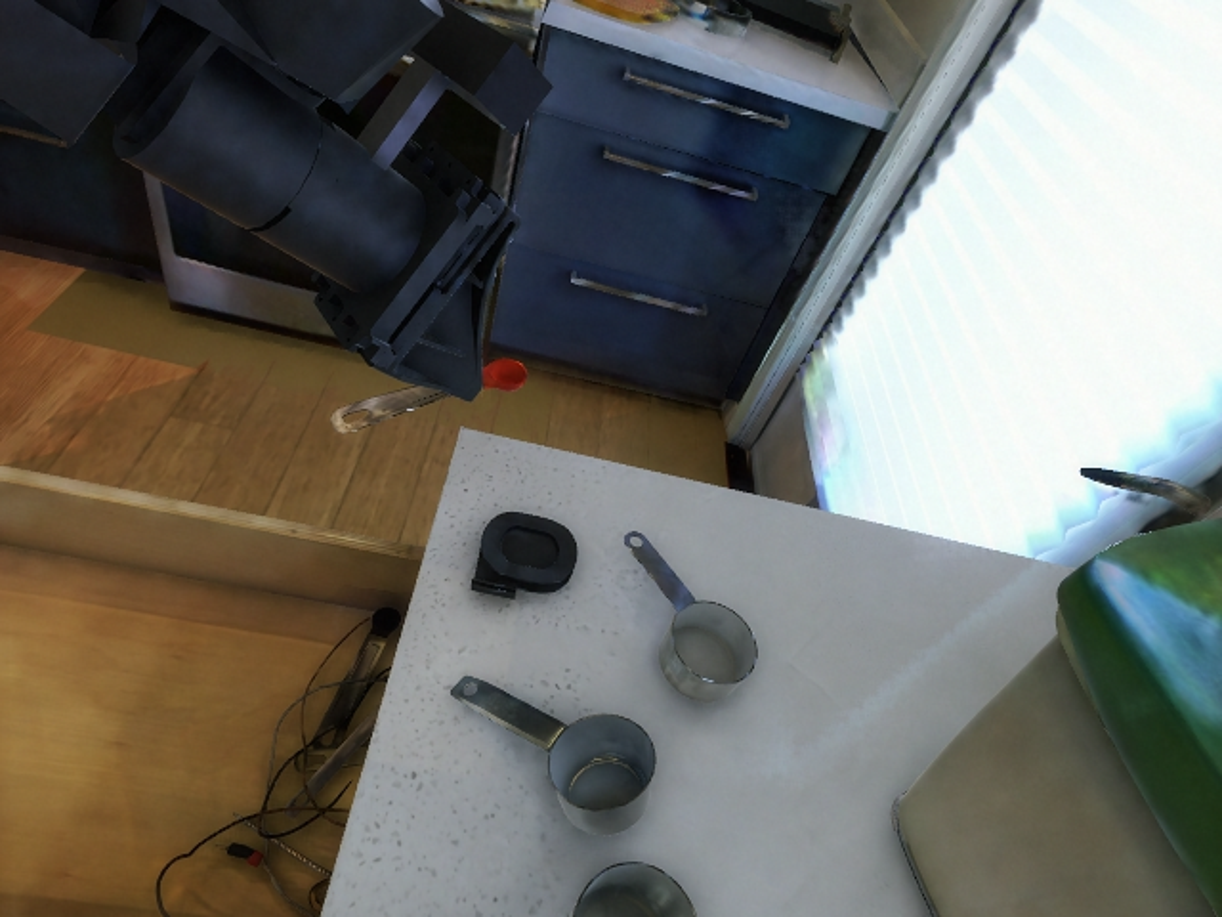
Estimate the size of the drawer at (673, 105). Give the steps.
Physical span ~ 64.9 cm
Endpoints: (544, 68), (854, 157)
Span in the image = sqrt((854 - 544)**2 + (157 - 68)**2) = 323 px
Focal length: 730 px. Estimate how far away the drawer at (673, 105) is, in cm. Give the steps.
Depth = focal length * physical span / span in the image = 730 * 64.9 / 323 = 146.7 cm
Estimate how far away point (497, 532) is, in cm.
47.3
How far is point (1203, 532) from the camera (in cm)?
31.0
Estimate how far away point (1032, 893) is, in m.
0.330
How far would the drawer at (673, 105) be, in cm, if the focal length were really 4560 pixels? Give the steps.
Depth = focal length * physical span / span in the image = 4560 * 64.9 / 323 = 916.2 cm
